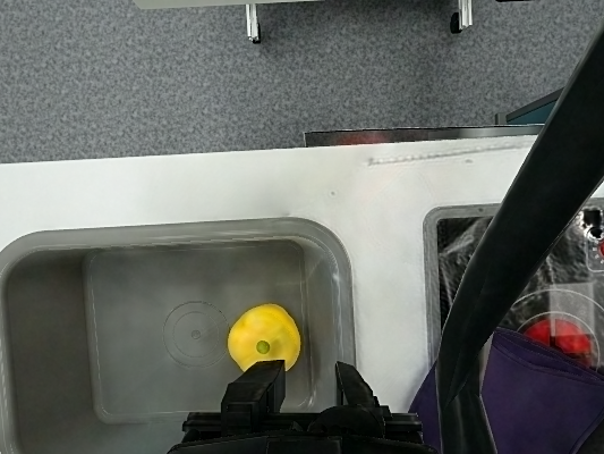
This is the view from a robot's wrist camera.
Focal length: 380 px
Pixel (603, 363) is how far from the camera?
246 millimeters
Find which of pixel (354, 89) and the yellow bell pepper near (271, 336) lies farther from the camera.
pixel (354, 89)
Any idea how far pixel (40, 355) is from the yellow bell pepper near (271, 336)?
168 millimeters
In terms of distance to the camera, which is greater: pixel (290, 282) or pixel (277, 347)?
pixel (290, 282)
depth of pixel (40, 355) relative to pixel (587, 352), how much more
38 millimeters
